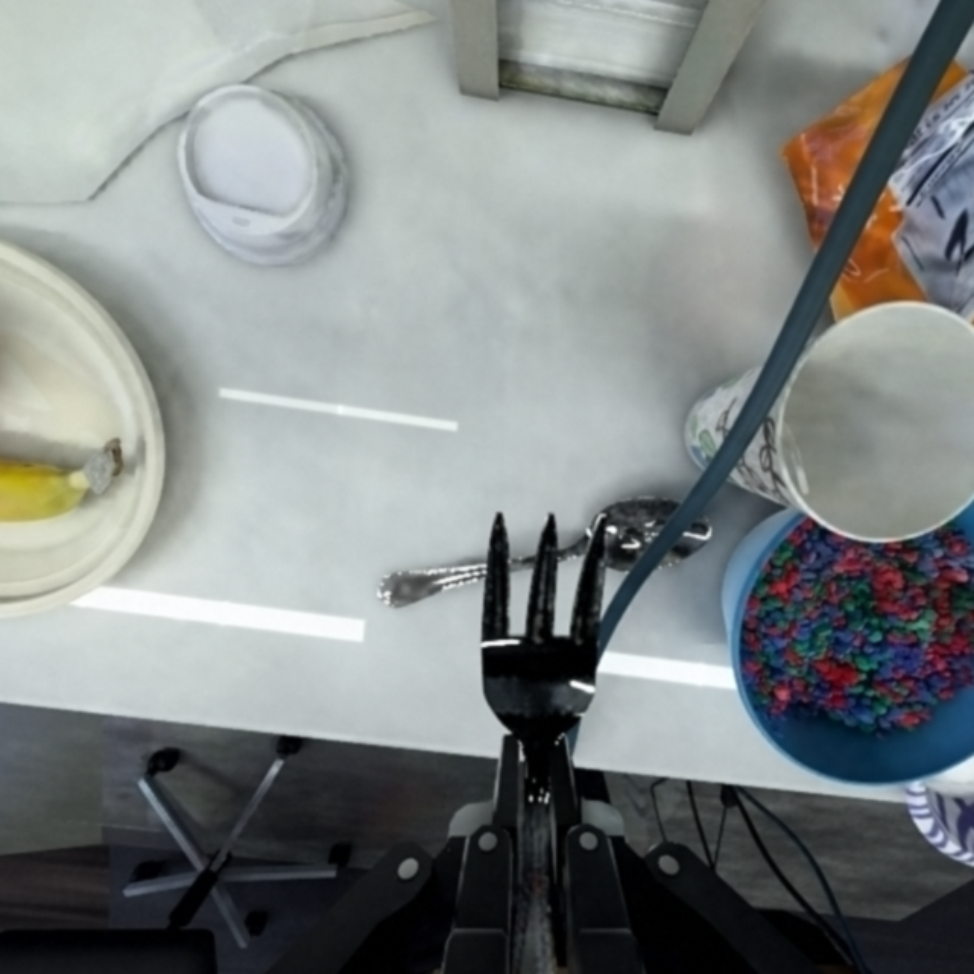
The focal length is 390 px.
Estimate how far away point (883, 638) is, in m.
0.241
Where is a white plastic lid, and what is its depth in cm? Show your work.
Location: (277, 210)
Opposite edges: (206, 230), (319, 117)
Span in pixels = sqrt((319 - 206)^2 + (230 - 117)^2) = 160 px
Actual span ≈ 9.1 cm
Depth = focal length * actual span / span in pixels = 390 * 9.1 / 160 = 22.2 cm
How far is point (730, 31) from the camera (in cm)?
17.4
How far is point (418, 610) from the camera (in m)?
0.269
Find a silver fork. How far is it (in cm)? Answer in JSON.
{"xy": [531, 675], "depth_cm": 13.8}
